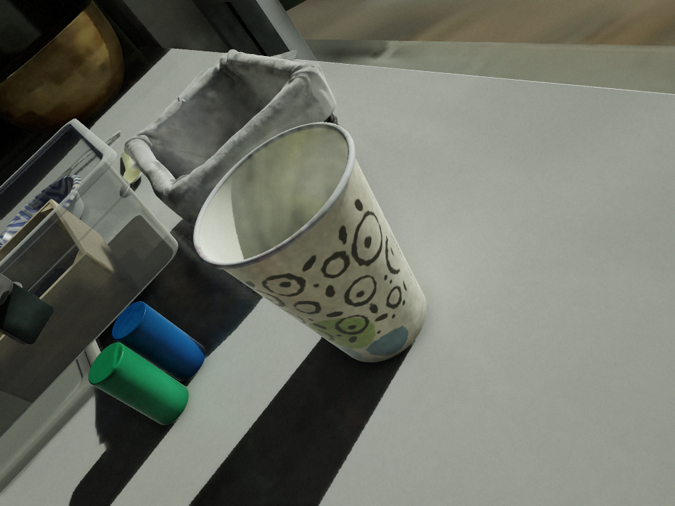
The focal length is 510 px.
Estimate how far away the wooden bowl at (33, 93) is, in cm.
97.9
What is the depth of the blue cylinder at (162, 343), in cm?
35.1
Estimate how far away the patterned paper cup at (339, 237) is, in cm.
27.4
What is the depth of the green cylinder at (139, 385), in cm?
33.0
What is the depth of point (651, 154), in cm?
27.9
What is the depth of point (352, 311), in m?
0.246
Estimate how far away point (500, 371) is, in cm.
24.7
